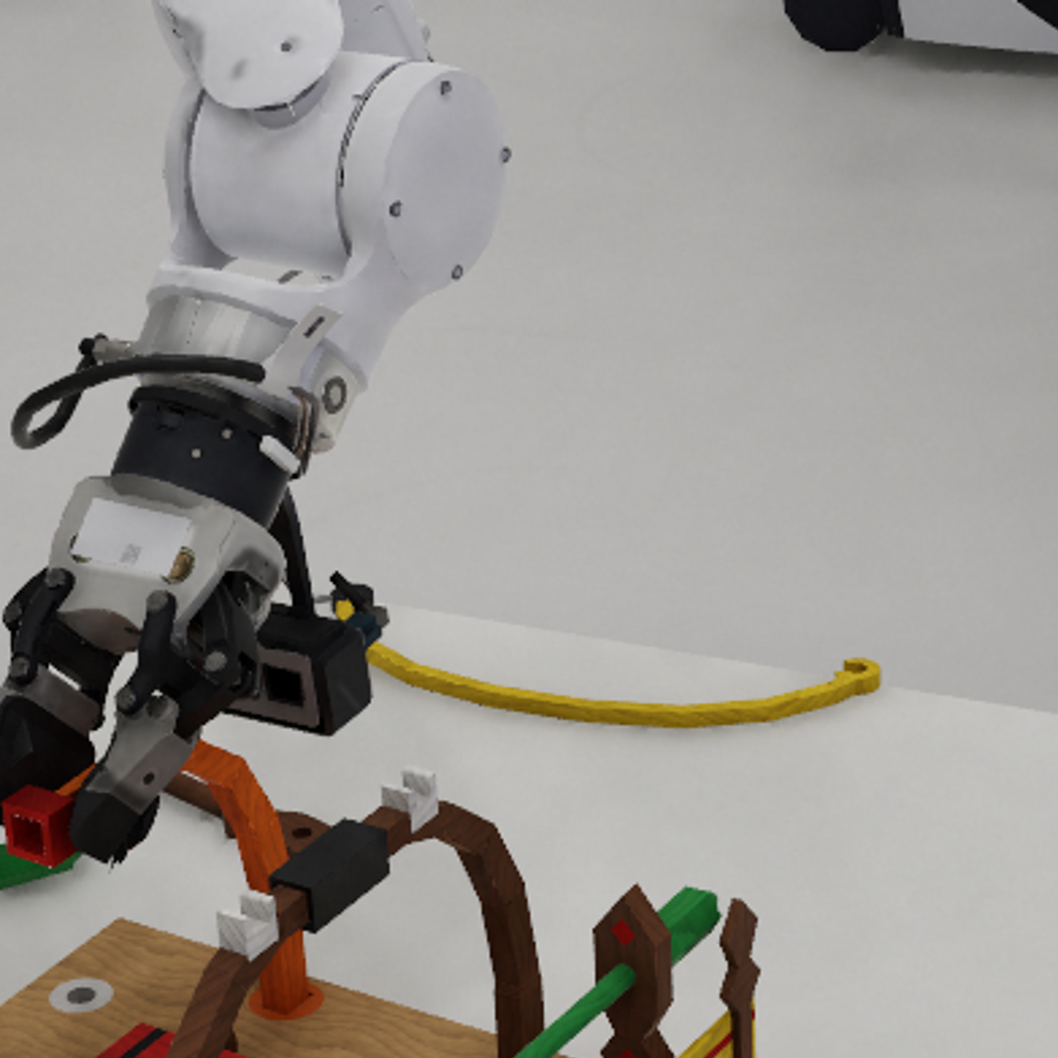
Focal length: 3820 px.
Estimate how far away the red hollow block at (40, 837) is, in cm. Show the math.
True size ≈ 2.6 cm
Edges: (37, 787), (42, 865)
Size in pixels = √((42 − 37)² + (865 − 787)²) = 78 px
Depth = focal length × true size / size in pixels = 3820 × 2.6 / 78 = 127.3 cm
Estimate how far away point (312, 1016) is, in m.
1.396
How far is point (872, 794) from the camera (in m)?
1.567
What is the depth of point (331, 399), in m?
1.275
